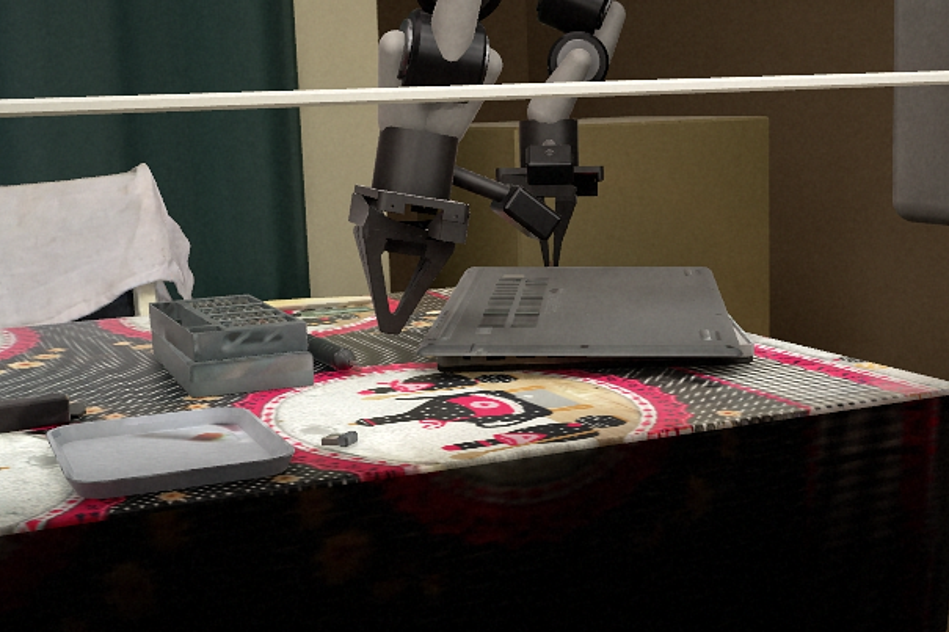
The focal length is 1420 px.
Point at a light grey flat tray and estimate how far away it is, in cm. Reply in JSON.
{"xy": [145, 449], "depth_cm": 84.0}
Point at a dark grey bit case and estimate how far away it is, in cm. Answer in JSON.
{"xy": [297, 364], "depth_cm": 101.4}
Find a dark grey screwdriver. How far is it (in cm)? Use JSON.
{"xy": [322, 350], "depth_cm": 109.2}
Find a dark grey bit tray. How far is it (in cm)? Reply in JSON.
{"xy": [286, 334], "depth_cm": 101.7}
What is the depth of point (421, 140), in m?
0.984
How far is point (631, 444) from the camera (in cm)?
84.6
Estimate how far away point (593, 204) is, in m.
2.867
